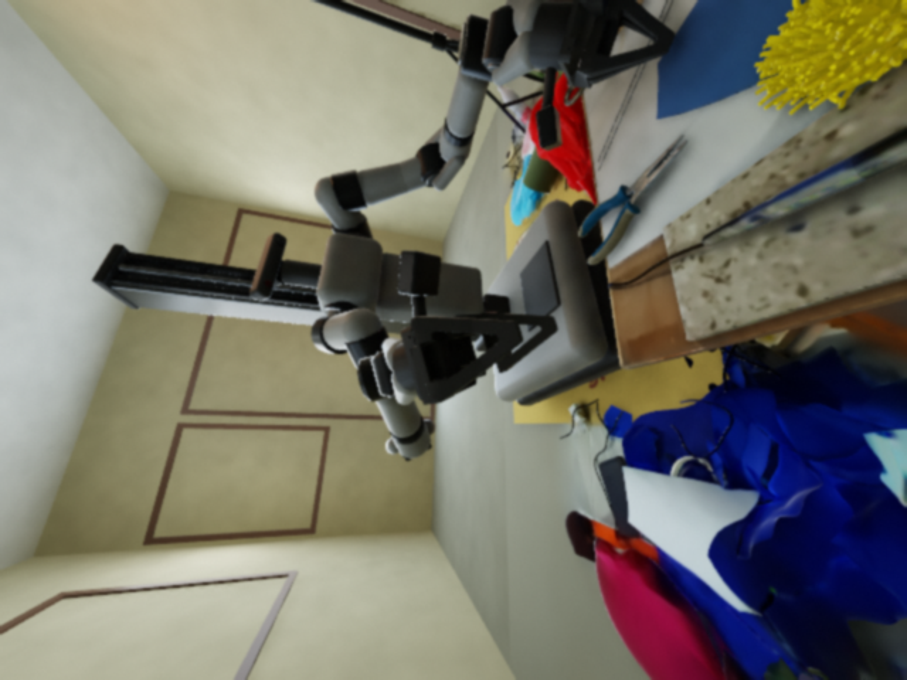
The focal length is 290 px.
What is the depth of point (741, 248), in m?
0.233
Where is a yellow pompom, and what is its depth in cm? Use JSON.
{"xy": [849, 30], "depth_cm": 17.2}
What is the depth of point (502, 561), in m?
1.206
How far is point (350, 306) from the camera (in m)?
0.654
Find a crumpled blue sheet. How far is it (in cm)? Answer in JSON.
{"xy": [792, 485], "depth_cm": 38.0}
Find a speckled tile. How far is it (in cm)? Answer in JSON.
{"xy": [723, 282], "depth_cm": 24.4}
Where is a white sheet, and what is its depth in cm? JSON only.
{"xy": [695, 506], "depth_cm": 48.0}
